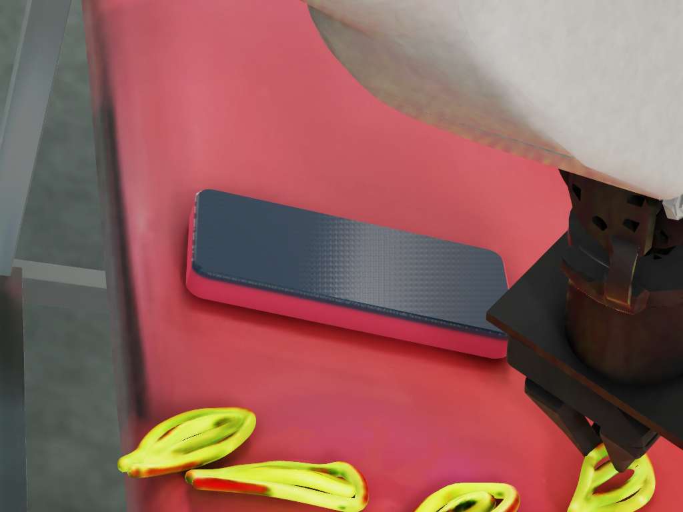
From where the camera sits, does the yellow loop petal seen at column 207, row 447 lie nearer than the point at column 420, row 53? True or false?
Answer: False
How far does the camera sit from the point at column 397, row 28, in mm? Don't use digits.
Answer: Five hundred forty-three millimetres
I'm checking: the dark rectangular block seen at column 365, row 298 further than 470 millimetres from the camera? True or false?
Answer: True
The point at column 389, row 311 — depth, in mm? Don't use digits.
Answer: Nine hundred millimetres
